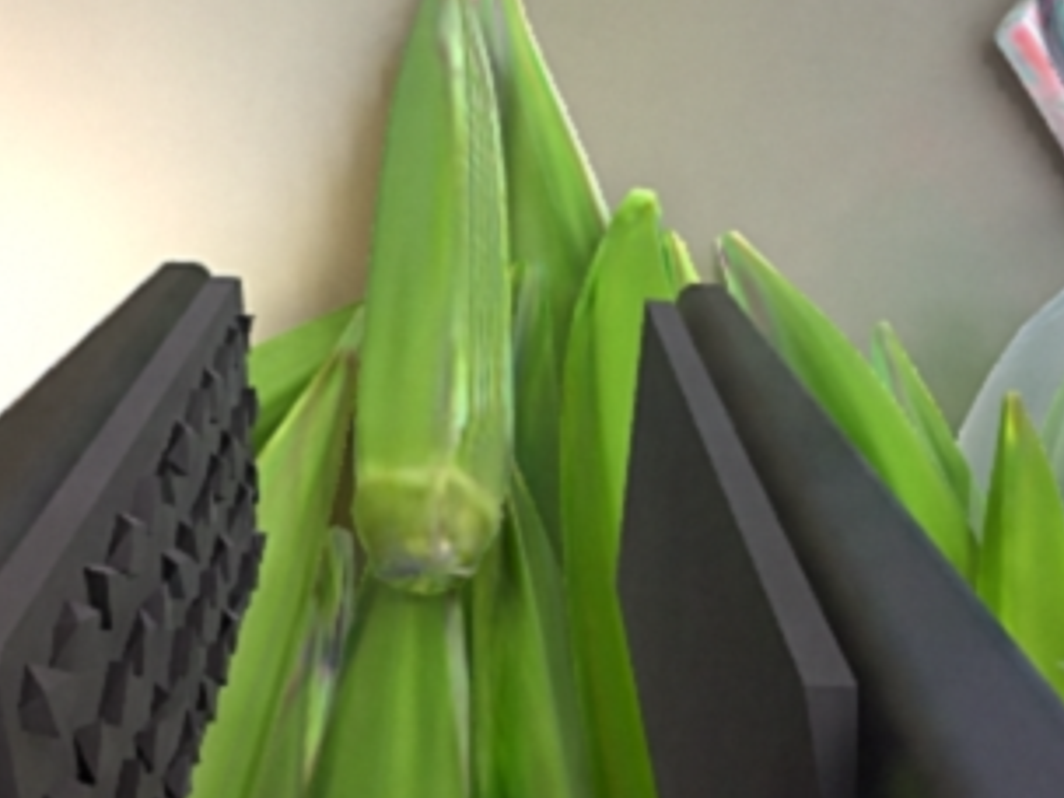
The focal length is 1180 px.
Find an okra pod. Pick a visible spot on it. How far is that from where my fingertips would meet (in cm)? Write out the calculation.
Where the fingertips would meet: at (442, 437), depth: about 9.2 cm
Okra pod: at (446, 369), depth: about 16.2 cm
Ahead = object depth - fingertip depth = 16.2 - 9.2 = 7.0 cm
Right of the fingertips: about -0.3 cm
Down from the fingertips: about -1.6 cm
Distance = sqrt(ahead^2 + right^2 + down^2) = sqrt(7.0^2 + (-0.3)^2 + (-1.6)^2) = 7.2 cm
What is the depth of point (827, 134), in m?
0.291
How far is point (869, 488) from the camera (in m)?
0.056
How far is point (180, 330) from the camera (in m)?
0.074
